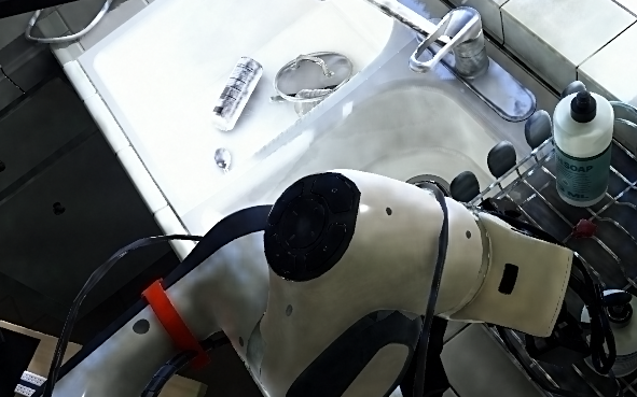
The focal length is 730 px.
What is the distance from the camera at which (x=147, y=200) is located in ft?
3.907

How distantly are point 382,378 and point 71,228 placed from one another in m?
1.527

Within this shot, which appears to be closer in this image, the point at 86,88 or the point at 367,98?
the point at 367,98

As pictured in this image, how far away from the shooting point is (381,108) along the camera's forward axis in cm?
119.2

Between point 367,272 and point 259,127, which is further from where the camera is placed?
point 259,127

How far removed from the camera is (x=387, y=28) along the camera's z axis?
4.492 feet

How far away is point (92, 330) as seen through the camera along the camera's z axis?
1177 mm

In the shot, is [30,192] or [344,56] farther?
[30,192]

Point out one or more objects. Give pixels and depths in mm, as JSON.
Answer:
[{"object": "glass lid", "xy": [294, 79], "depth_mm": 1466}, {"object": "slim can", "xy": [229, 111], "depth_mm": 1483}, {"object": "chrome faucet", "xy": [508, 99], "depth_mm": 1064}]

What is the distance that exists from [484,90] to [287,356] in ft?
2.387

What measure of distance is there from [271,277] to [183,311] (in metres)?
0.113

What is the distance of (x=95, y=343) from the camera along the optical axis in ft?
1.715

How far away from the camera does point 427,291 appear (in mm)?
465

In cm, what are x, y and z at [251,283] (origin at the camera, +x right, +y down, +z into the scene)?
(-4.6, 5.9, 50.3)

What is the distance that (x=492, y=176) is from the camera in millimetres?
1225

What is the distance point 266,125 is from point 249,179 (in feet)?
1.198

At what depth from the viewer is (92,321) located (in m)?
2.221

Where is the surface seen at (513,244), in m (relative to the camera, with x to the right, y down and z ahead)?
(0.134, 0.032, 0.495)
